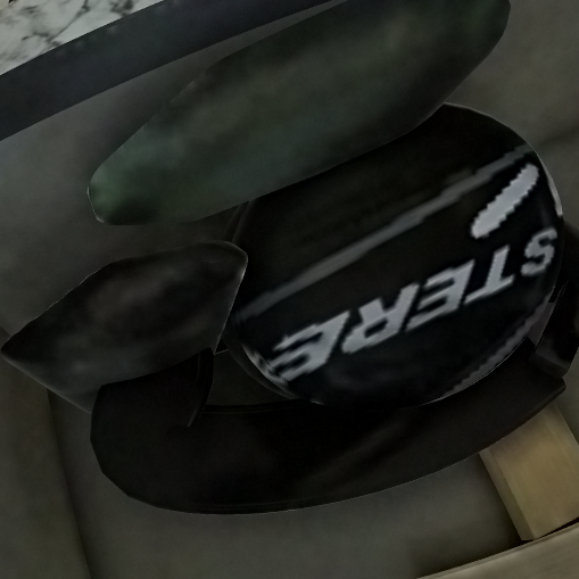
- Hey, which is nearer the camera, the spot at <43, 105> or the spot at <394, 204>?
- the spot at <43, 105>
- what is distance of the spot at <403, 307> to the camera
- 13.8 cm
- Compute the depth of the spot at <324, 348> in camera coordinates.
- 14.0 cm
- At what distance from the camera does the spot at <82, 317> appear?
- 12.2 cm
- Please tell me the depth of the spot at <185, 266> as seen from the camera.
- 12.0 cm
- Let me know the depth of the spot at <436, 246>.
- 13.7 cm
